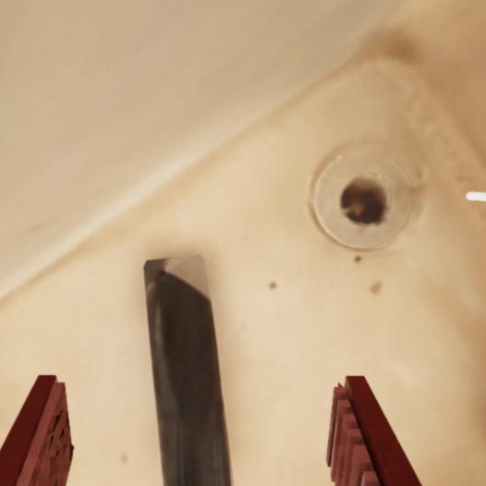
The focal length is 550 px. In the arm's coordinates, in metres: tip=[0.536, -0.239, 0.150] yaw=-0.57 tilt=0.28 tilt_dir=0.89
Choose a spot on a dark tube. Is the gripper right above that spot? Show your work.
Dark tube: at (199, 402)
Where the gripper would land: (189, 275)
Error right in the image ≈ 0.004 m
Error up in the image ≈ -0.056 m
Image right, in the arm's axes = (cos(yaw), sin(yaw)) = (cos(-0.57), sin(-0.57)) = (0.842, -0.540)
Image up, in the arm's axes = (-sin(yaw), cos(yaw)) = (0.540, 0.842)
Move = error right × image right + error up × image up = 0.004 × (0.842, -0.540) + (-0.056) × (0.540, 0.842) = (-0.027, -0.049) m
New position = tip + move = (0.536, -0.239) + (-0.027, -0.049) = (0.509, -0.288) m
Length of the move = √((-0.027)² + (-0.049)²) = 0.056 m
Lined up (within 0.02 m)? 0.056 ≥ 0.02, so no
